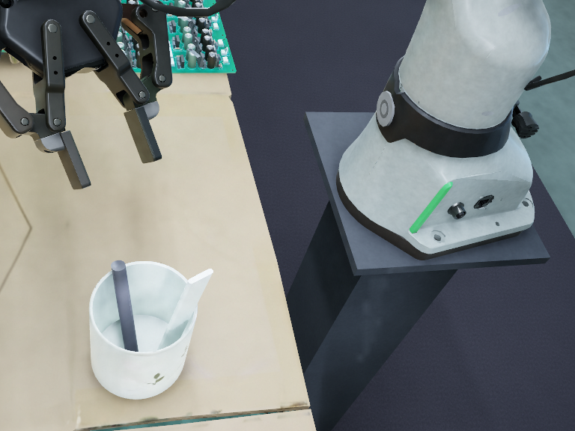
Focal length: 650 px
> The white flat stick at (188,293): more than 27 cm from the lens or not? Answer yes or no.
yes
> How far from the camera would you say the dark cylindrical rod at (123,308) is? Roughly is fine.
about 52 cm
> How far is the surface at (275,91) from me, looking through this camera? Roughly is fine.
about 197 cm
> Determine whether the surface at (155,278) is positioned farther from the camera than the surface at (429,314). Answer yes or no.
no
> Estimate how far the white flat stick at (188,293) lies from the dark cylindrical rod at (123,308) in the physical scene. Roughly is fine.
about 9 cm
